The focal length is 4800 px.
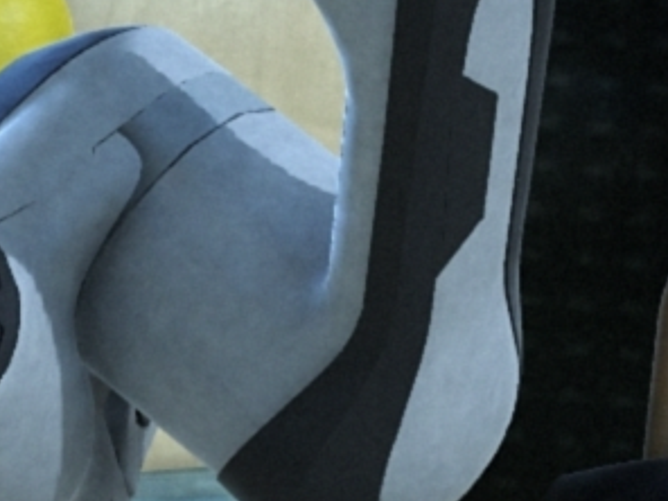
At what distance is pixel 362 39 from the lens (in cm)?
128.8

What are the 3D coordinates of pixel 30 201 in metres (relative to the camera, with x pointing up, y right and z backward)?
(0.014, -0.087, -1.373)

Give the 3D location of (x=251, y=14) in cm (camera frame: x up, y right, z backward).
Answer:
(8.8, -3.1, -178.4)

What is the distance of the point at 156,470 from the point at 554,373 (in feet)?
2.544

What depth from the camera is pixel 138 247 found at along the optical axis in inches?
54.74

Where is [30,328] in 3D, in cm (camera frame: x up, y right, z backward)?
(-2.2, -8.6, -135.0)

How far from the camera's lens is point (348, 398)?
1358mm

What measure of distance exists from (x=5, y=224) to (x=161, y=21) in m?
0.431

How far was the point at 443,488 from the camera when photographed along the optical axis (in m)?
1.394

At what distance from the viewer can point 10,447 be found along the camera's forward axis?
136.3 cm

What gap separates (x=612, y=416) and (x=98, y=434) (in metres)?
1.023

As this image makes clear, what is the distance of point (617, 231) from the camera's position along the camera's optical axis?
98.19 inches

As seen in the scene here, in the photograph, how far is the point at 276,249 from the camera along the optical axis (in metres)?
1.381

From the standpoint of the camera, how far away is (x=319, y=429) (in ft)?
4.477

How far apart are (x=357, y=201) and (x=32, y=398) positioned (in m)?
0.113

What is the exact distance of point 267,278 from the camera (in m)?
1.378
